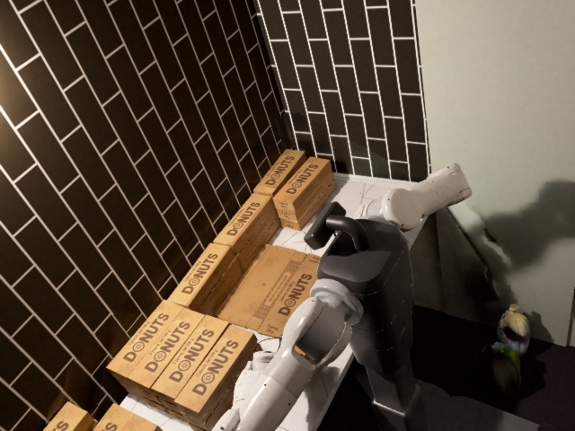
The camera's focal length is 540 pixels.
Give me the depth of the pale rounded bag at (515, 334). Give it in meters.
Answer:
About 2.20 meters.
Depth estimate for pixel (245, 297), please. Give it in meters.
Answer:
About 1.92 meters.
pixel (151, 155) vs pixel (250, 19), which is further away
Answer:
Pixel (250, 19).
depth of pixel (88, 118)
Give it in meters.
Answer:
About 1.45 meters.
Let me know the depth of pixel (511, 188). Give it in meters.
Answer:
About 1.89 meters.
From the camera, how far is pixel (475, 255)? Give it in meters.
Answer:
About 2.21 meters.
